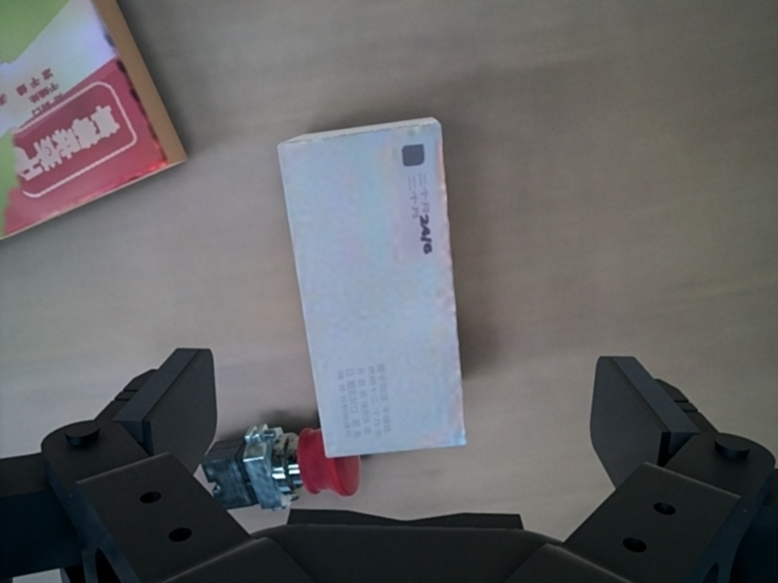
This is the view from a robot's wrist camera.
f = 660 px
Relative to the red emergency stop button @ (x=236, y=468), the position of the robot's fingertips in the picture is higher.
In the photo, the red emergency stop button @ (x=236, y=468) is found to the left of the gripper.
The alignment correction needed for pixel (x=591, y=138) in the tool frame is 0.08 meters to the right and 0.05 meters up.
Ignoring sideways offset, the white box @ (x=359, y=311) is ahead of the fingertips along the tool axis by 0.09 meters.
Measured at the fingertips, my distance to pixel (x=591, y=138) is 0.18 meters.
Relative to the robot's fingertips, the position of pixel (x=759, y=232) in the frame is higher.
